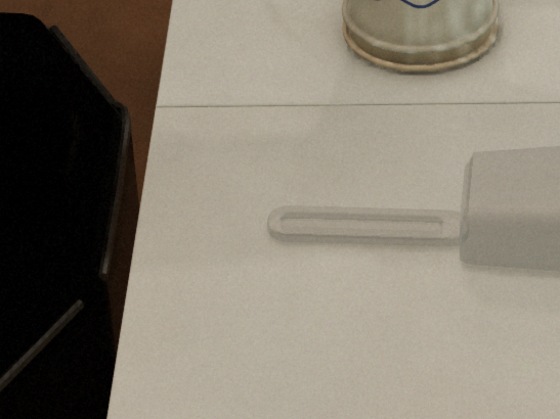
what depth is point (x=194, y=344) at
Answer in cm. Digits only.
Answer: 111.4
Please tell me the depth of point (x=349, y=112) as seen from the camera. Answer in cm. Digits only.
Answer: 124.5
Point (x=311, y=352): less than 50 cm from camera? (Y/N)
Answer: N.
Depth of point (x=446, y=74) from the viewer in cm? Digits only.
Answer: 126.7
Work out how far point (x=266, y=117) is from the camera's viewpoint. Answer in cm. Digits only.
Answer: 124.6
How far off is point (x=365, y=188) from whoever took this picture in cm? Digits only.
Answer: 119.7
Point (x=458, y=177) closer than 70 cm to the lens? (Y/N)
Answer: N.
